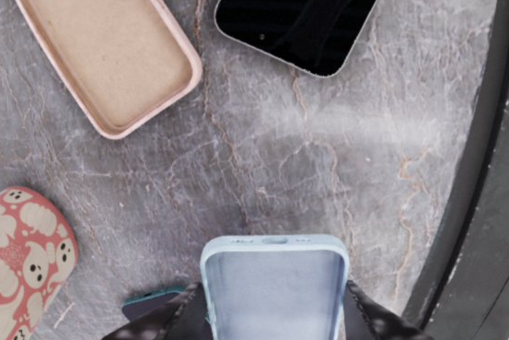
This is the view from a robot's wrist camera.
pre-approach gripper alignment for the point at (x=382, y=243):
73 mm to the right, then 23 mm up.
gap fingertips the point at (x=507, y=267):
201 mm.
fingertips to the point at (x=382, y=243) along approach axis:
49 mm.
